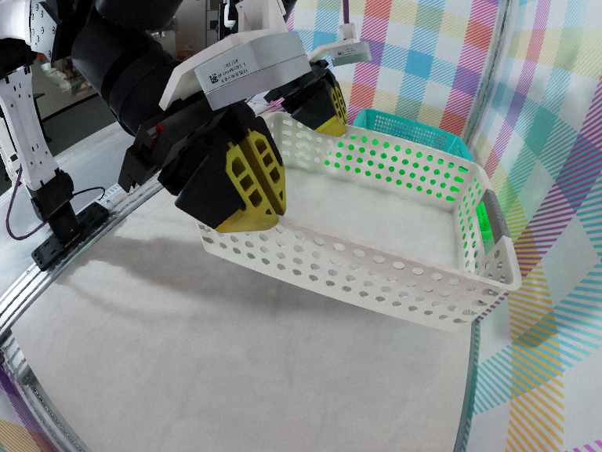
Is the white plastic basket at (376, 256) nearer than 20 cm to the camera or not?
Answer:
No
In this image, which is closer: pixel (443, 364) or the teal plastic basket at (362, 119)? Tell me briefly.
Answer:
Pixel (443, 364) is in front.
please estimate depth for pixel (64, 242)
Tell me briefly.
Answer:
Around 38.7 cm.
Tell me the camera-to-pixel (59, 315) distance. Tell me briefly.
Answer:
Somewhere near 30.9 cm.
